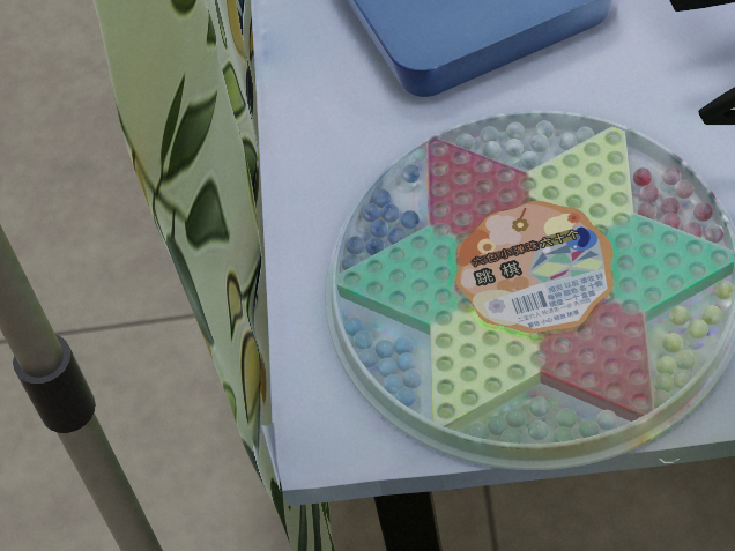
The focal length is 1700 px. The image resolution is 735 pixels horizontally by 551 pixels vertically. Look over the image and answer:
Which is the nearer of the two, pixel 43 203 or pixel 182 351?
pixel 182 351

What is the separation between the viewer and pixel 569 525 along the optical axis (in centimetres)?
186.0

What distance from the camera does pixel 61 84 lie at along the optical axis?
2.303m

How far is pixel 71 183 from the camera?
2.205 m

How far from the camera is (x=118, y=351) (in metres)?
2.051

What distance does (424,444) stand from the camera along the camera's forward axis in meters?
1.089

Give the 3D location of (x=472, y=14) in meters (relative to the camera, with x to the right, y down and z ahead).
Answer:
(0.079, -0.198, 1.288)

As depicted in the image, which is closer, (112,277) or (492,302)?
(492,302)

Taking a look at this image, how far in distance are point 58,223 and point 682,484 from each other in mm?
852

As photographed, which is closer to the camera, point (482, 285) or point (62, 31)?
point (482, 285)

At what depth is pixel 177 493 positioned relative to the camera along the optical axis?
1.935m

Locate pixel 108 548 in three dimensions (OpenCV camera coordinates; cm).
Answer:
(-29.1, 30.6, 190.6)

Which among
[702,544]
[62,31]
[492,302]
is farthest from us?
[62,31]

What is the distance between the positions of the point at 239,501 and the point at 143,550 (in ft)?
3.070

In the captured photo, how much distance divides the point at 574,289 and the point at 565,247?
0.034 meters

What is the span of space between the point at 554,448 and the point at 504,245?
0.156 m

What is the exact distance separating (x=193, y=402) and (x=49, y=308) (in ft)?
0.784

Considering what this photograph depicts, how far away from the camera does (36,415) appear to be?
2.014 m

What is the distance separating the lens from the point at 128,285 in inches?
82.83

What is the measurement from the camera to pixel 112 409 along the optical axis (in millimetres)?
2007

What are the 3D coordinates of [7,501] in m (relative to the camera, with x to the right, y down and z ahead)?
(-0.415, 0.261, 1.953)

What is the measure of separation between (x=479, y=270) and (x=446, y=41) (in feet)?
0.728

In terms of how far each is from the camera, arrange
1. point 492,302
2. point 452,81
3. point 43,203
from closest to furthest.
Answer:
point 492,302
point 452,81
point 43,203
